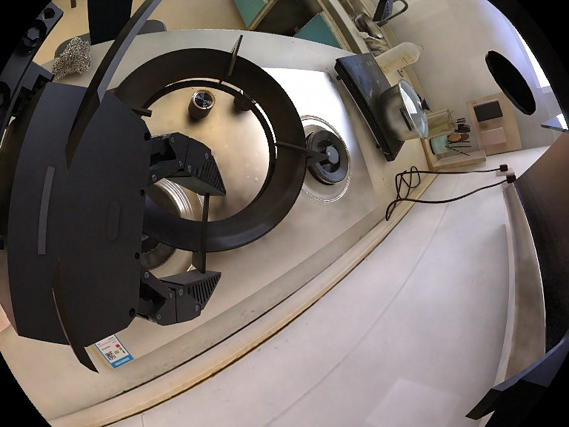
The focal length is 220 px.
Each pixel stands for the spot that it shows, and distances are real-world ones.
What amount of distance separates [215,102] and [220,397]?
48.9 centimetres

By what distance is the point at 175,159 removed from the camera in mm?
115

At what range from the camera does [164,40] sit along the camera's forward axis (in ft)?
0.987

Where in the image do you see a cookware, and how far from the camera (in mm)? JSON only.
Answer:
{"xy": [407, 94], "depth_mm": 516}

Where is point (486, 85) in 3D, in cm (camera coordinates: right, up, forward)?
(116.9, 74.0, 70.8)

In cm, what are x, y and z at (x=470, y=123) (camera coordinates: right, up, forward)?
(112.6, 54.6, 90.0)

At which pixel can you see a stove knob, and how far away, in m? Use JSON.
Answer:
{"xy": [198, 102], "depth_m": 0.302}

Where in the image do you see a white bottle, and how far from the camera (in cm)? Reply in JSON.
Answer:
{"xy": [385, 61], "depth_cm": 69.9}

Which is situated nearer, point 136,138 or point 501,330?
point 136,138

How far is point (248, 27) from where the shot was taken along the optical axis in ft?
3.831

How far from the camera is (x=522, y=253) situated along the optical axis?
0.462 feet

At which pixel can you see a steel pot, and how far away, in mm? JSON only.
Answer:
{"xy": [387, 101], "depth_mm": 562}

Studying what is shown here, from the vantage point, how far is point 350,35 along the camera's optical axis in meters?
0.719

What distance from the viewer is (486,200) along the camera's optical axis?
17.93 inches

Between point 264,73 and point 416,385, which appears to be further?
point 264,73

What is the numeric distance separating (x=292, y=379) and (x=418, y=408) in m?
0.169

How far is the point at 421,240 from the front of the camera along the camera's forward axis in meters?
0.454

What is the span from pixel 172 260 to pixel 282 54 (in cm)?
54.8

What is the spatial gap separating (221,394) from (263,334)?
12.8 cm

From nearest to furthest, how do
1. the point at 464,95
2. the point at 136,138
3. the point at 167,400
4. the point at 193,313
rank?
the point at 136,138 → the point at 193,313 → the point at 167,400 → the point at 464,95

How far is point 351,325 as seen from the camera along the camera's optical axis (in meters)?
0.301

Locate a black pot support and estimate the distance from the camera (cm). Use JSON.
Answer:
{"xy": [289, 127], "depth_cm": 27.4}

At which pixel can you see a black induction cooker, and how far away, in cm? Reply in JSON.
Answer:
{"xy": [355, 75], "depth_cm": 54.9}
